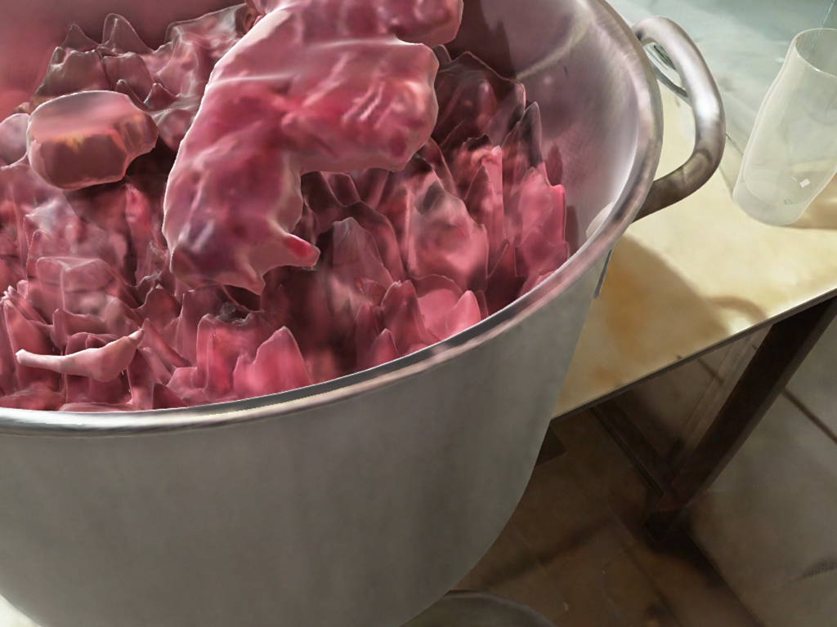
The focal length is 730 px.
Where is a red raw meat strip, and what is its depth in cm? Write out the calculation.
Position in the image: (248, 207)
Edges: (205, 90), (381, 168)
Apparent span = √((381 − 205)² + (168 − 90)²) = 193 px
Actual span ≈ 7.0 cm
Distance from the camera = focal length × actual span / apparent span = 730 × 7.0 / 193 = 26.5 cm
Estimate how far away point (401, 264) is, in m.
0.316
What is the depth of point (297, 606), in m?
0.270
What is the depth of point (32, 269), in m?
0.294
